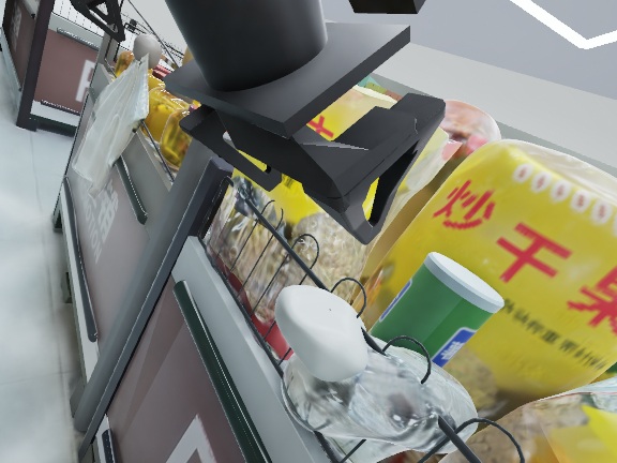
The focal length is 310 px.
How far is the hanging white plastic bag at (x=99, y=152) from where the picture was taken (millimetres)? Tell me briefly.
774 millimeters.

Along the viewing direction, how far away is the spot at pixel (x=524, y=441) (millimetres)? Answer in a sentence.
The camera is 261 millimeters from the spot at pixel (x=524, y=441).

Depth reading at the spot at pixel (x=412, y=118) (millimetres)? Tell me briefly.
Approximately 117 millimeters.

Give me the depth of the spot at pixel (x=546, y=431). (in millimetres) Answer in a sentence.
It's roughly 255 millimeters from the lens.

